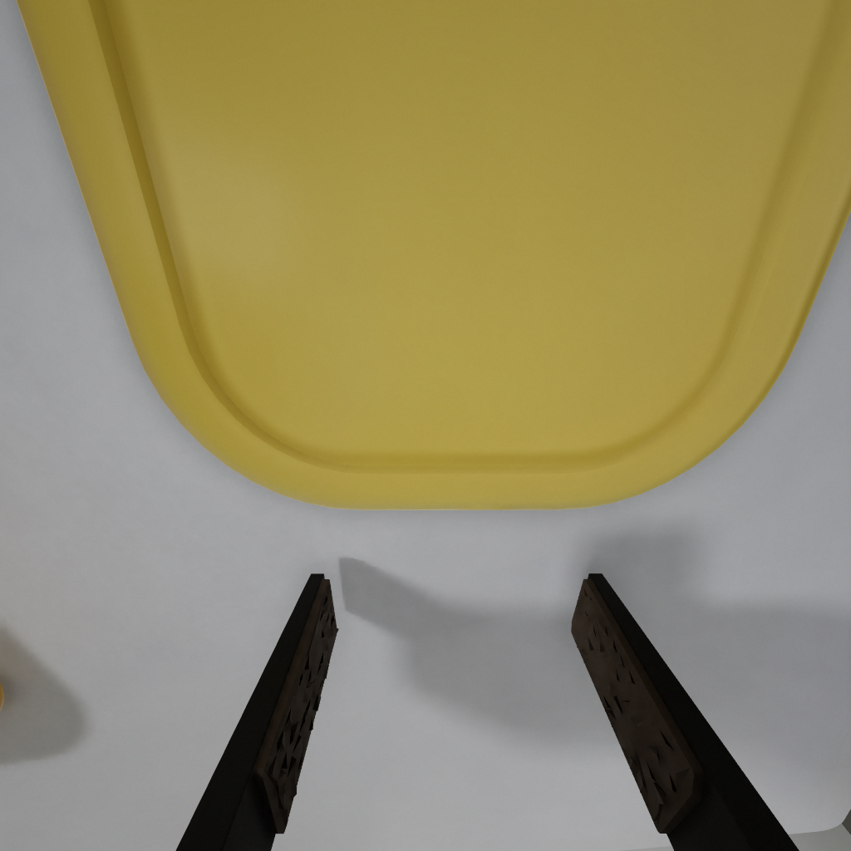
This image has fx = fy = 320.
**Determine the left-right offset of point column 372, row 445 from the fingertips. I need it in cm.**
Best guess: 2.5cm left.

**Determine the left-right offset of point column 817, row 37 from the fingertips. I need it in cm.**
Best guess: 6.3cm right.

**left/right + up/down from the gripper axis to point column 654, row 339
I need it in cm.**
Go 4.7cm right and 8.4cm up.

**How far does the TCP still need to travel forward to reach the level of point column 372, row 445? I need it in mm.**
Around 6mm forward.

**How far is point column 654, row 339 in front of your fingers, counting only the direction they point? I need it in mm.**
I'd say 6mm.

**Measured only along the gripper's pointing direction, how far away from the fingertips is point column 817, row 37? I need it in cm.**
That'd be 0.7cm.

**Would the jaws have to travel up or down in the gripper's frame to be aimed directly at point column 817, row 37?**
The gripper should go up.

